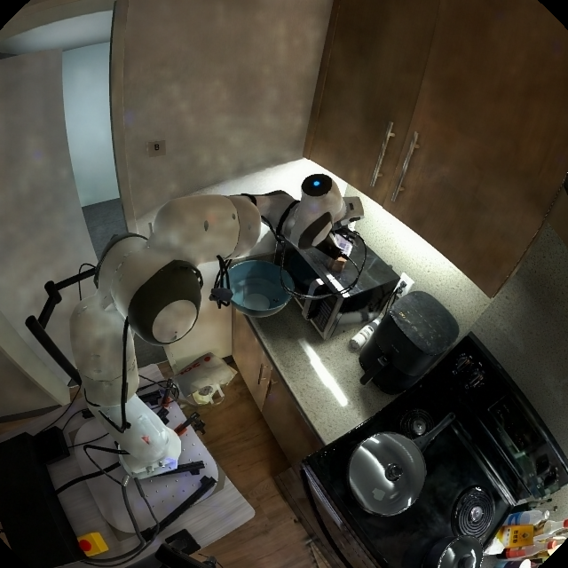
the lidded pan @ (x=391, y=479) depth: 0.546 m
the point at (x=355, y=295) or the white plastic bag @ (x=205, y=369) nearer camera: The point at (x=355, y=295)
the point at (x=201, y=414) distance from viewpoint: 1.519 m
depth of the oven @ (x=353, y=556): 0.539 m
depth of the wooden cabinet door @ (x=369, y=145): 0.689 m
